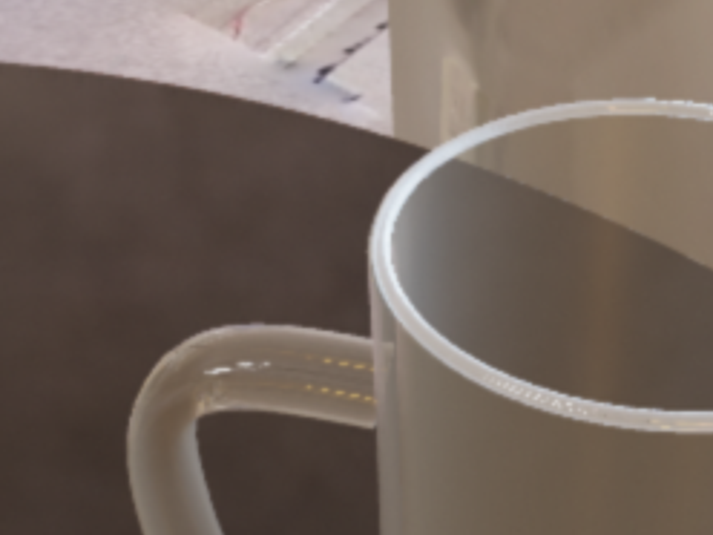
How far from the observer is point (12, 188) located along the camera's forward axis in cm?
52.5

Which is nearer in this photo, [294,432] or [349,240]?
[294,432]

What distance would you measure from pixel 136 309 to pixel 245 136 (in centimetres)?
11.5

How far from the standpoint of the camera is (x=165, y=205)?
51.2 cm

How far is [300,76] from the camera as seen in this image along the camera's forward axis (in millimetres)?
2190

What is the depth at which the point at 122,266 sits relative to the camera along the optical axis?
0.482 meters

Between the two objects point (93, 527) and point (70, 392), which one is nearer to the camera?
point (93, 527)

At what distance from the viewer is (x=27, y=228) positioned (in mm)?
502

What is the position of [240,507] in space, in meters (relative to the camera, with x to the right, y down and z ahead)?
(-0.032, 0.065, 0.386)

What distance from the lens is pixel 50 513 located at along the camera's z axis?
0.387m

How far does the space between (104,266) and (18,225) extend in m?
0.044

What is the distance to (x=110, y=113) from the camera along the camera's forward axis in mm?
571

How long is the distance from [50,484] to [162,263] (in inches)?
4.25

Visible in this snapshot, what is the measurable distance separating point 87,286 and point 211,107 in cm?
12.7

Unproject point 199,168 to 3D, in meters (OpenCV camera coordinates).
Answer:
(-0.060, -0.038, 0.533)

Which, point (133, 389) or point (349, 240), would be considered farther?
point (349, 240)

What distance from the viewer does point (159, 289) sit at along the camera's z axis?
470mm
